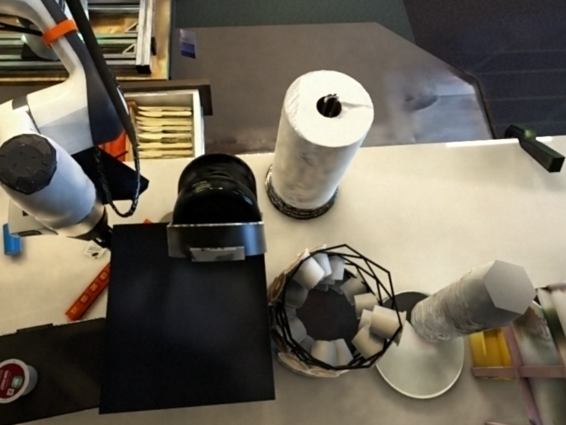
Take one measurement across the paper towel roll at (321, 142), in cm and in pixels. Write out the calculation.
Real span ≈ 13.9 cm
Edge pixels: (280, 120), (352, 159)
Apparent span = √((352 − 280)² + (159 − 120)²) = 82 px
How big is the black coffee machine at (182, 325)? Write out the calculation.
Real span ≈ 23.8 cm
Edge pixels: (175, 202), (187, 406)
Apparent span = √((187 − 175)² + (406 − 202)²) = 204 px
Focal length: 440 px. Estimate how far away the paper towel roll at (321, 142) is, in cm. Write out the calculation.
Distance = focal length × real span ÷ apparent span = 440 × 13.9 ÷ 82 = 74.6 cm
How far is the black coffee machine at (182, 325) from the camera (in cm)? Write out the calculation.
Distance = focal length × real span ÷ apparent span = 440 × 23.8 ÷ 204 = 51.3 cm
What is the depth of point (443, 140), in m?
2.066
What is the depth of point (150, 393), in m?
0.506
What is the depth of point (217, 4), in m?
2.353
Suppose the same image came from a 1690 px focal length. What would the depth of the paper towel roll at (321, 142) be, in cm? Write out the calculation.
Distance = focal length × real span ÷ apparent span = 1690 × 13.9 ÷ 82 = 286.5 cm
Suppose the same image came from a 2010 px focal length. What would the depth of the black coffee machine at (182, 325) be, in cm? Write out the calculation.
Distance = focal length × real span ÷ apparent span = 2010 × 23.8 ÷ 204 = 234.5 cm
